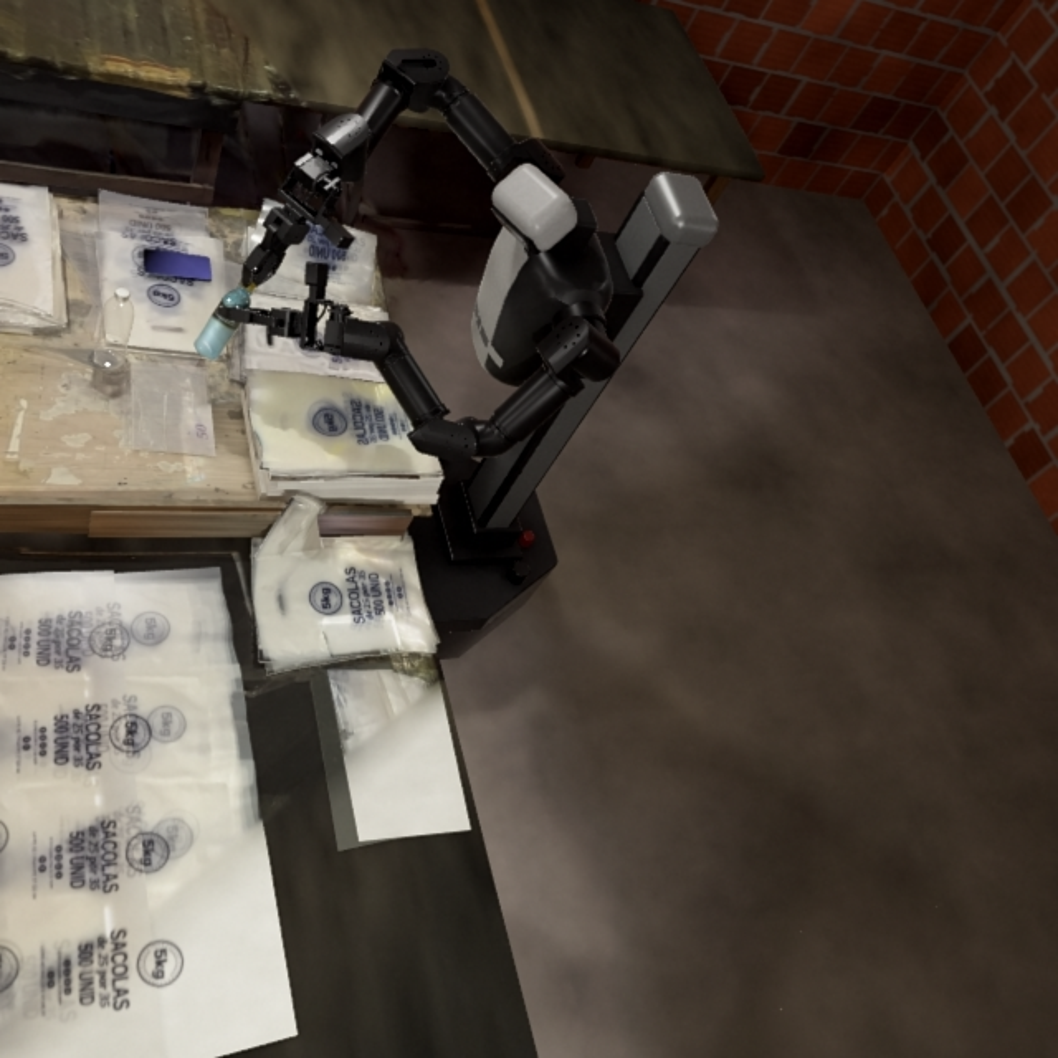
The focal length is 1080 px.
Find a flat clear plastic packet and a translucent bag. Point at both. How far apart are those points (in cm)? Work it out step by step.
Flat clear plastic packet: pixel (162, 399), depth: about 229.7 cm
Translucent bag: pixel (174, 217), depth: about 258.1 cm
Difference across the image: about 47.2 cm
Depth difference = 258.1 - 229.7 = 28.4 cm
Distance = sqrt(difference across the image^2 + depth difference^2) = sqrt(47.2^2 + 28.4^2) = 55.1 cm
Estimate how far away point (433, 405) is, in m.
2.15
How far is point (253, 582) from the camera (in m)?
2.14
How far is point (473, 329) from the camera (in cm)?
235.4
